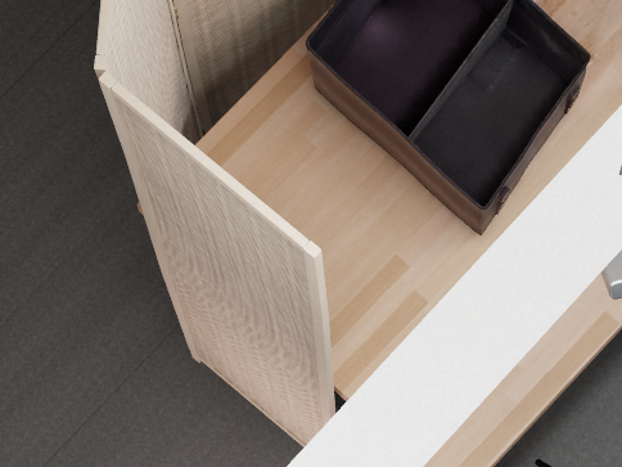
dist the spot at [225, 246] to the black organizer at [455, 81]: 0.7 m
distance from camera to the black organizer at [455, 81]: 4.6 m
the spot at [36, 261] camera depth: 5.4 m
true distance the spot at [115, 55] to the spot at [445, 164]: 1.0 m
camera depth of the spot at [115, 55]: 3.8 m
